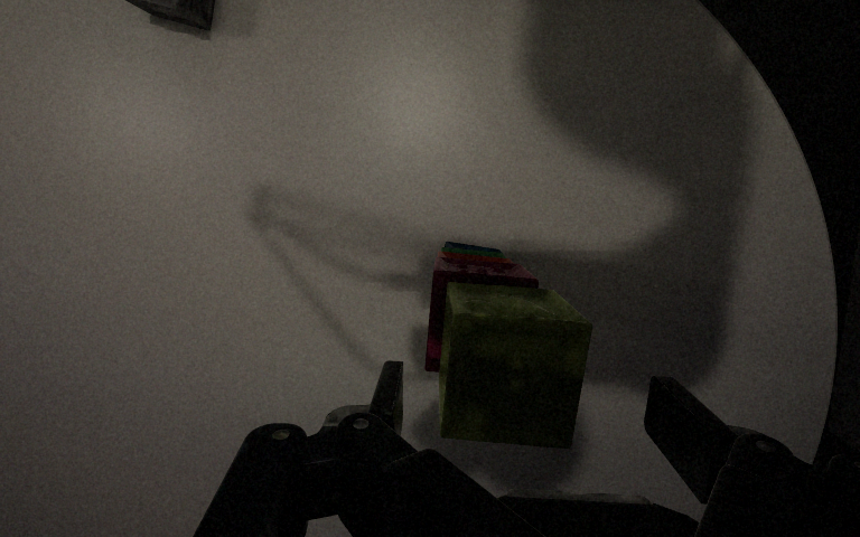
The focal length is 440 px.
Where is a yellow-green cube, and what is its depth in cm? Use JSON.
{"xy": [533, 340], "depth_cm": 17.1}
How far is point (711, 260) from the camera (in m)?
0.43
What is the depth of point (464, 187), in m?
0.42
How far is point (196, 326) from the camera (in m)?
0.46
